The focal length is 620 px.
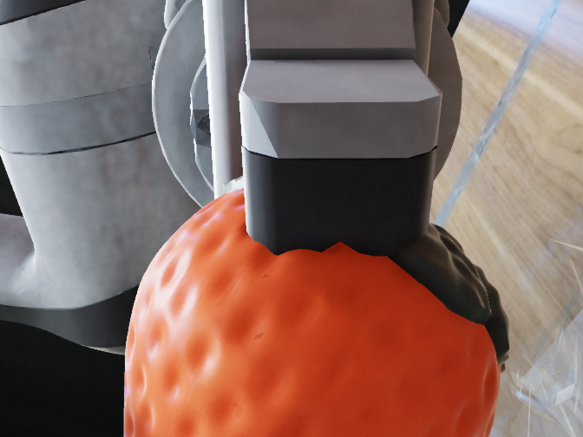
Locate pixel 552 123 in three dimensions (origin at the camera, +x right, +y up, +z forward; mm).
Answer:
(181, 66, 429)

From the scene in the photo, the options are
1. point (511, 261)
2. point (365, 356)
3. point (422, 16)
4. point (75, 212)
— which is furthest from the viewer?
point (511, 261)

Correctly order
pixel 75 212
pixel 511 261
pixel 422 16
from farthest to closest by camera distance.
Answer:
pixel 511 261, pixel 75 212, pixel 422 16

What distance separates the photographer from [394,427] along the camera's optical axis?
53mm

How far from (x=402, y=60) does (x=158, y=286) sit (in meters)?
0.035

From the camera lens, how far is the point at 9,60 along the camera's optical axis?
0.725 ft

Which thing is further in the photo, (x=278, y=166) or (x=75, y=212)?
(x=75, y=212)

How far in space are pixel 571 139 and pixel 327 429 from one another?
396 mm

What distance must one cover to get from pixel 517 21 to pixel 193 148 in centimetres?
45.5

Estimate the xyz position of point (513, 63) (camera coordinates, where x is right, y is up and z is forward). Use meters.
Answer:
(0.188, 0.131, 0.523)

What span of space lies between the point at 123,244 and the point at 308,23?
0.196 metres

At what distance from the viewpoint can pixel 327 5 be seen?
71mm

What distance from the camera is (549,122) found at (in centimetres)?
43.3

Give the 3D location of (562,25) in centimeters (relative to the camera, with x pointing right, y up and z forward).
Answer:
(20.2, 14.4, 45.9)

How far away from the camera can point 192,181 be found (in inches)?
7.24

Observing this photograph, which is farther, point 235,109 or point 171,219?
point 171,219

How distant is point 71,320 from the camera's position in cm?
27.3

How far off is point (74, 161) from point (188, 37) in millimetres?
91

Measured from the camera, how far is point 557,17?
47.1 cm

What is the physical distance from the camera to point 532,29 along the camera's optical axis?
508mm

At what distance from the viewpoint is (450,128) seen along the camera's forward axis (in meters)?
0.177

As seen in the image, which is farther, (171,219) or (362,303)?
(171,219)

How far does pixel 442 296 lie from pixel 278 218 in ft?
0.055
